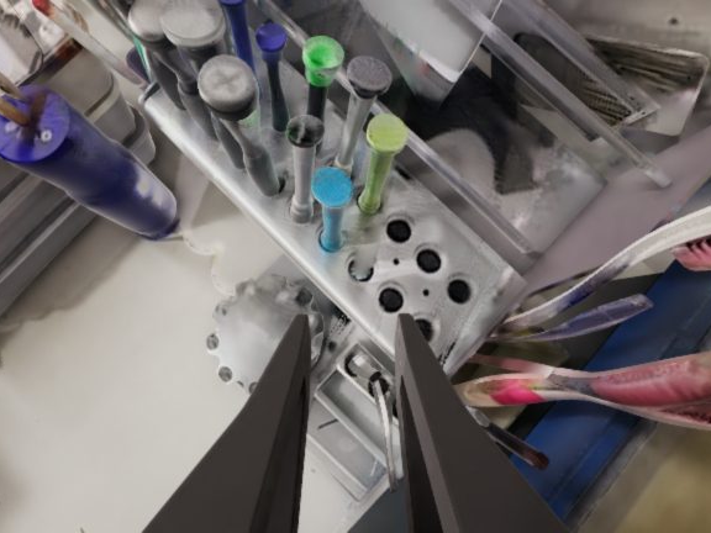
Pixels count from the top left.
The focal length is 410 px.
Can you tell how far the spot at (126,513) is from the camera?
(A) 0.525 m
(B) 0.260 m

B

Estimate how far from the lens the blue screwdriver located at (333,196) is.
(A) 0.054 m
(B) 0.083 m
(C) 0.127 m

C

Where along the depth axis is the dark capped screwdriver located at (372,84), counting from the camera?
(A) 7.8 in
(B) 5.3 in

B

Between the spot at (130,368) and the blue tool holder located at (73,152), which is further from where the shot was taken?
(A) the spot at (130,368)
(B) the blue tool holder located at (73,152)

A

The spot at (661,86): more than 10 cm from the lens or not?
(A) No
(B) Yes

B

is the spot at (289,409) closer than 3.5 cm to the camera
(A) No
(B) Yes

A

